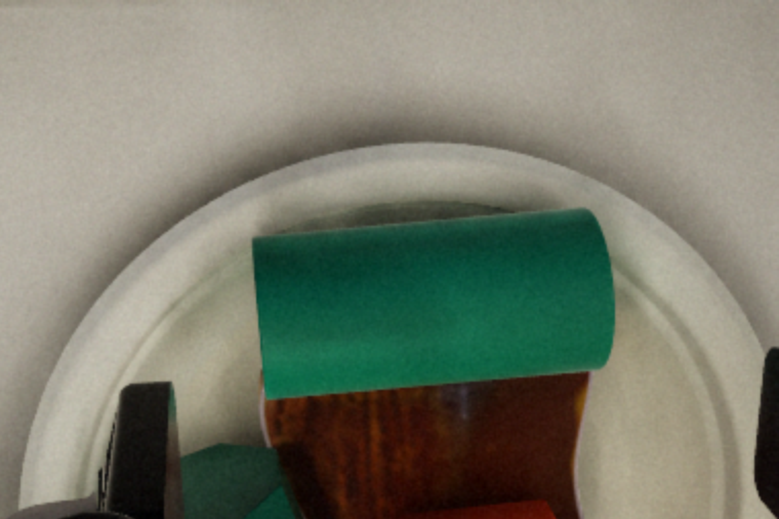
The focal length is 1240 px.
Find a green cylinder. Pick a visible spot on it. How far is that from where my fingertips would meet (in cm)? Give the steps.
Where the fingertips would meet: pixel (455, 395), depth ≈ 17.2 cm
Green cylinder: pixel (347, 284), depth ≈ 20.8 cm
Forward = object depth - fingertip depth = 20.8 - 17.2 = 3.6 cm
Right of the fingertips ≈ -1.2 cm
Down from the fingertips ≈ -1.6 cm
Total distance = √(forward² + right² + down²) = √(3.6² + (-1.2)² + (-1.6)²) = 4.1 cm
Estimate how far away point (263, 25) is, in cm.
23.1
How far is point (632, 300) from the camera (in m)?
0.237
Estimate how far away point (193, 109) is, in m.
0.234
